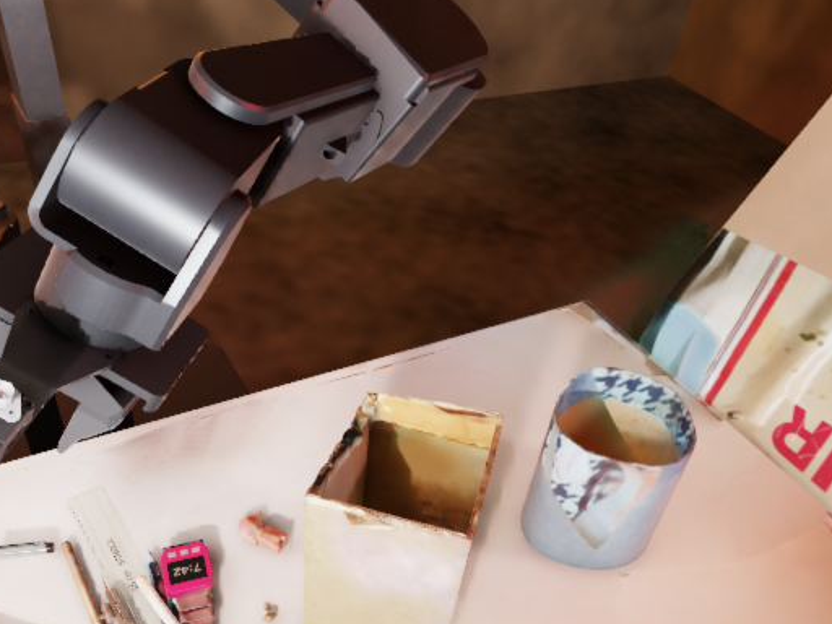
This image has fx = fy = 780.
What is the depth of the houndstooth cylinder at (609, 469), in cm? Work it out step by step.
Physical size ≈ 17.9 cm
Edges: (577, 568), (641, 375)
Size in pixels = √((641 − 577)² + (568 − 375)²) = 203 px
Distance = focal length × physical size / size in pixels = 780 × 17.9 / 203 = 68.8 cm
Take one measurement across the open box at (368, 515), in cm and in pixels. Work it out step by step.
Physical size ≈ 10.9 cm
Edges: (303, 499), (470, 542)
Size in pixels = √((470 − 303)² + (542 − 499)²) = 172 px
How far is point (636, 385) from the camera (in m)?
0.70
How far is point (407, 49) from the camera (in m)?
0.48
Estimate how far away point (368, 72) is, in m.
0.48
